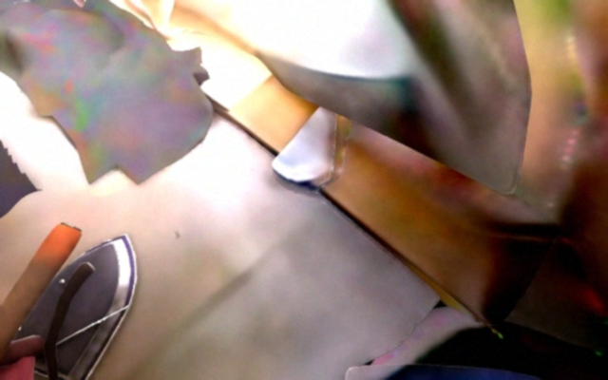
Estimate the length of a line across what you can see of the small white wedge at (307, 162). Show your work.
Physical size ~ 14.3 cm
Edges: (288, 185), (335, 131)
Size in pixels = sqrt((335 - 288)**2 + (185 - 131)**2) = 72 px
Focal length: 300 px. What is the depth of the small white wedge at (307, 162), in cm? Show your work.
Depth = focal length * physical size / size in pixels = 300 * 14.3 / 72 = 59.6 cm
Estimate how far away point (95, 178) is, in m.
0.615
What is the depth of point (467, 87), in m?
0.415
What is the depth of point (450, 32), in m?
0.387
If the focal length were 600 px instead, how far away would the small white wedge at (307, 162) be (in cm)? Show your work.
Depth = focal length * physical size / size in pixels = 600 * 14.3 / 72 = 119.2 cm
